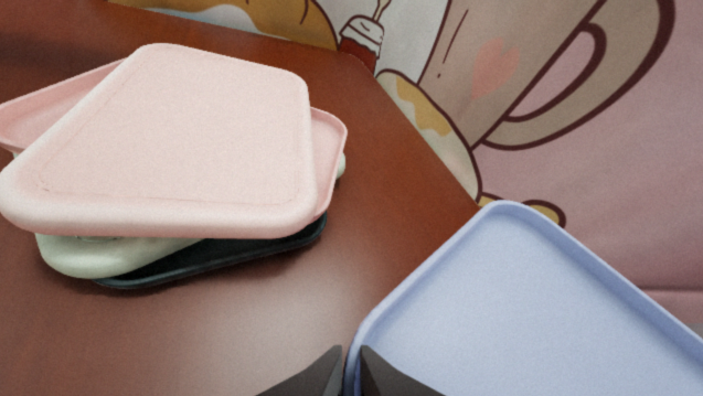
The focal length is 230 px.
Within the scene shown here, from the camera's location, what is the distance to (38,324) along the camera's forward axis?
129mm

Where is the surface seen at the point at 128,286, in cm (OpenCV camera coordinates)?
(-13.5, 5.3, 14.1)

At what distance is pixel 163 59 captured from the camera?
0.734 ft

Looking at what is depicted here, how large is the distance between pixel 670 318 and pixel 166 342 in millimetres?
284

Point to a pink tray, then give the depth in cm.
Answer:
(148, 168), 14.1 cm

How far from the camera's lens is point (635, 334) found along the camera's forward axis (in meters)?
0.13

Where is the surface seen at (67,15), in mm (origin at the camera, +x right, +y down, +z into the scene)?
(-414, -266, 339)

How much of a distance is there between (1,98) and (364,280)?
377mm

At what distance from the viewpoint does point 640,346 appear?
0.12m

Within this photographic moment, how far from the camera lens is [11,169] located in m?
0.12

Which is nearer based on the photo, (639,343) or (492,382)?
(492,382)

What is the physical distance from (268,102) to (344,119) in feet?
0.55

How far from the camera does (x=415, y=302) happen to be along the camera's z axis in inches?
4.42

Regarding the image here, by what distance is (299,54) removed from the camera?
50.0cm

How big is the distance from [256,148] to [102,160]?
8.6 centimetres

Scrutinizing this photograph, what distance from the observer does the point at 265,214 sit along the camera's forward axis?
5.65 inches

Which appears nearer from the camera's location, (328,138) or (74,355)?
(74,355)

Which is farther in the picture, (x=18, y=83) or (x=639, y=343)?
(x=18, y=83)
